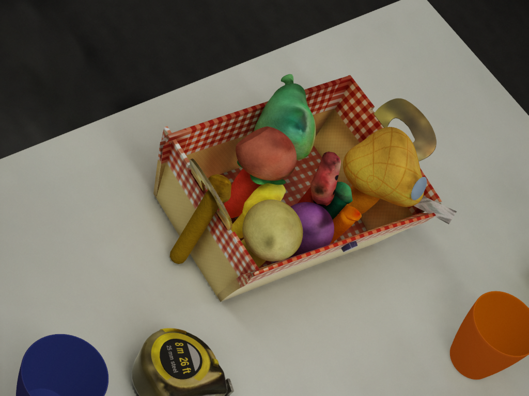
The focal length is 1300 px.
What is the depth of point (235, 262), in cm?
126.4
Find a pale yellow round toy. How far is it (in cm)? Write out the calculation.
Position in the image: (266, 240)
Opposite edges: (253, 205), (288, 257)
Size in pixels = sqrt((288 - 253)**2 + (257 - 205)**2) = 63 px
True size ~ 6.0 cm
Depth = focal length * true size / size in pixels = 1300 * 6.0 / 63 = 123.8 cm
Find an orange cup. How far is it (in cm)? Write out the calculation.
Position in the image: (489, 332)
Opposite edges: (474, 379), (516, 297)
Size in pixels = sqrt((516 - 474)**2 + (379 - 297)**2) = 92 px
True size ~ 9.8 cm
Depth = focal length * true size / size in pixels = 1300 * 9.8 / 92 = 138.5 cm
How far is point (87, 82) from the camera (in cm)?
244.2
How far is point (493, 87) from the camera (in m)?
1.672
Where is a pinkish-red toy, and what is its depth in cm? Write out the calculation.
Position in the image: (322, 182)
Opposite edges: (313, 176), (335, 188)
Size in pixels = sqrt((335 - 313)**2 + (188 - 176)**2) = 25 px
True size ~ 2.6 cm
Depth = focal length * true size / size in pixels = 1300 * 2.6 / 25 = 135.2 cm
